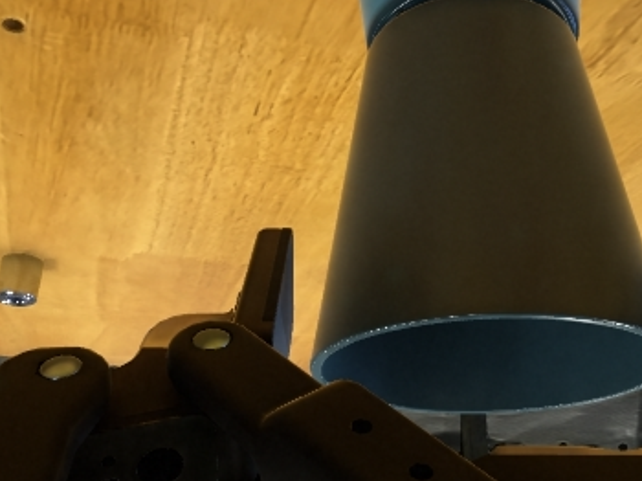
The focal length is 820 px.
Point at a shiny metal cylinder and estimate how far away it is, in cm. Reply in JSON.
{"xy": [22, 268], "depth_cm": 54.3}
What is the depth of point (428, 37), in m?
0.19
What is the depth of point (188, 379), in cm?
10.3
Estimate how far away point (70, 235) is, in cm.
52.4
